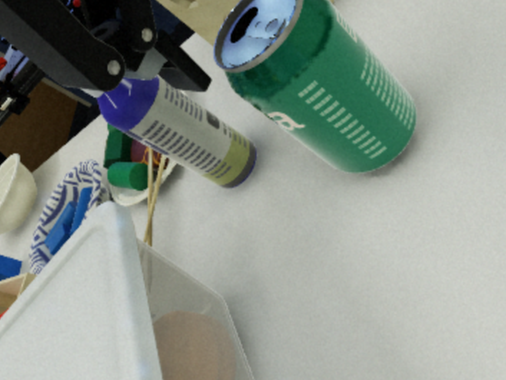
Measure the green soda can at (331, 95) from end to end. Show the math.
Physical size ≈ 12.5 cm
Edge pixels: (238, 2), (394, 158)
Size in pixels = √((394 − 238)² + (158 − 2)²) = 221 px
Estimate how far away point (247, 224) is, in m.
0.309
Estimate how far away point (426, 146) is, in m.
0.235
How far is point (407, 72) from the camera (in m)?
0.269
